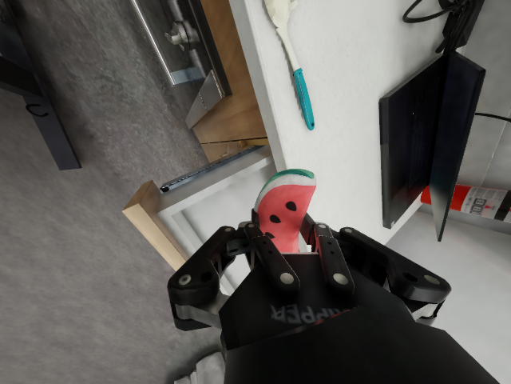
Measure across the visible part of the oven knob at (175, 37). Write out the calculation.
True size ~ 3.5 cm
Opposite edges: (168, 40), (186, 33)
Size in the image = sqrt((186 - 168)**2 + (40 - 33)**2) = 19 px
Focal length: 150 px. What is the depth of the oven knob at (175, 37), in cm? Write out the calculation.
Distance = focal length * true size / size in the image = 150 * 3.5 / 19 = 27.6 cm
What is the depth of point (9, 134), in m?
0.610
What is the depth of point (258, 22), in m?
0.150
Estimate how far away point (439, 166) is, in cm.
36.1
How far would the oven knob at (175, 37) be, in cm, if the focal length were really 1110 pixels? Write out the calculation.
Distance = focal length * true size / size in the image = 1110 * 3.5 / 19 = 204.5 cm
